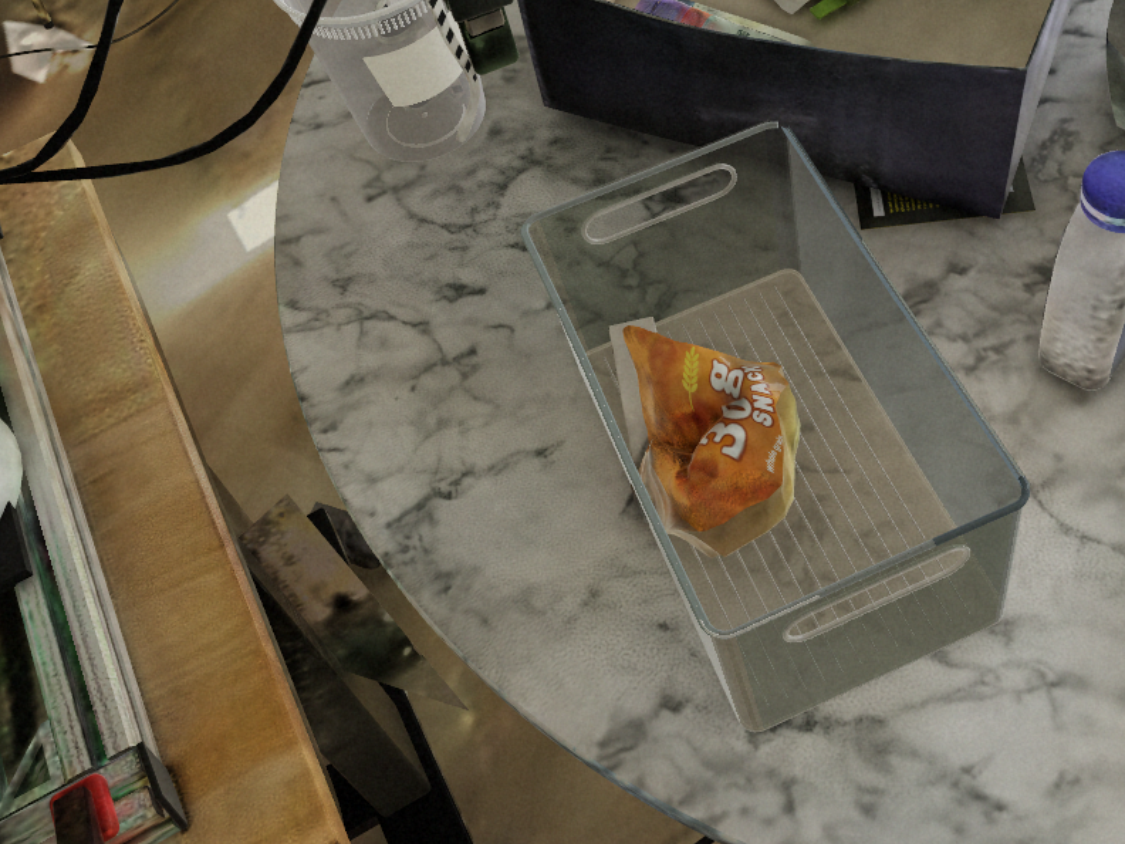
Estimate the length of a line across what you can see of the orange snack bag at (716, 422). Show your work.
True size ~ 10.3 cm
Edges: (708, 348), (731, 553)
Apparent size = sqrt((731 - 708)**2 + (553 - 348)**2) = 206 px
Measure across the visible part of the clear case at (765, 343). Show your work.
True size ~ 27.9 cm
Edges: (680, 154), (911, 663)
Apparent size = sqrt((911 - 680)**2 + (663 - 154)**2) = 559 px
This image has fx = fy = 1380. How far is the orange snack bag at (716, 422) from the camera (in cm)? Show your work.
Depth = focal length * true size / apparent size = 1380 * 10.3 / 206 = 69.0 cm
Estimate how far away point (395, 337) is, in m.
0.831
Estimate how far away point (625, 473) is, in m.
0.753
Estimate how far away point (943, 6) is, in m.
0.918
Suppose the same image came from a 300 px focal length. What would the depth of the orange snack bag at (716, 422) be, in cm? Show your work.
Depth = focal length * true size / apparent size = 300 * 10.3 / 206 = 15.0 cm
